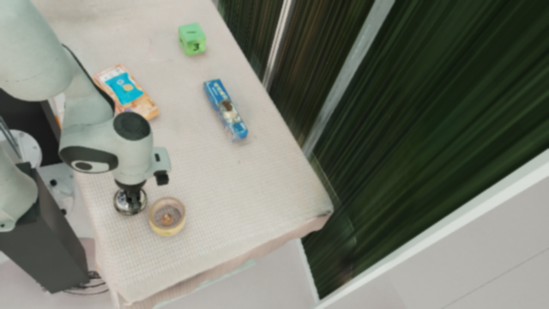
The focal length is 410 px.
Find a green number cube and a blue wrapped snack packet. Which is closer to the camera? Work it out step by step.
Green number cube: pixel (190, 41), depth ≈ 133.9 cm
Blue wrapped snack packet: pixel (129, 90), depth ≈ 121.3 cm
Compare the depths: 121.3 < 133.9
Closer to the camera: blue wrapped snack packet
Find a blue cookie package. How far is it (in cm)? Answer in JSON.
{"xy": [216, 87], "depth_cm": 130.1}
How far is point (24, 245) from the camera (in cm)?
115.4
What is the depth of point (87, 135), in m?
0.80
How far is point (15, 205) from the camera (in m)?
0.98
